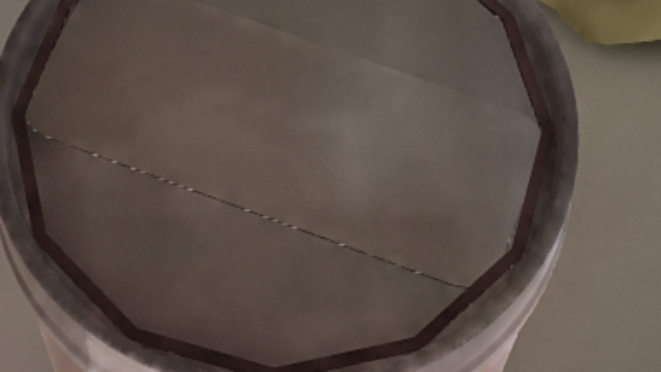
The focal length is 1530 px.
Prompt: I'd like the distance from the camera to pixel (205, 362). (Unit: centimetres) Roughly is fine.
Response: around 16 centimetres

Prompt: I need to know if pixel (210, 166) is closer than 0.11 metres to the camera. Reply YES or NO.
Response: NO

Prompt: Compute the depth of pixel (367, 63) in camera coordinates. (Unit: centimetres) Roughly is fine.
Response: around 17 centimetres

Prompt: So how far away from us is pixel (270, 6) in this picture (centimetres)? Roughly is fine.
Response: around 17 centimetres

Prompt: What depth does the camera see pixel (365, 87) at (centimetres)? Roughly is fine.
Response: around 17 centimetres

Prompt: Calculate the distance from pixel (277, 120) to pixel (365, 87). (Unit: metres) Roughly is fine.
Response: around 0.01 metres

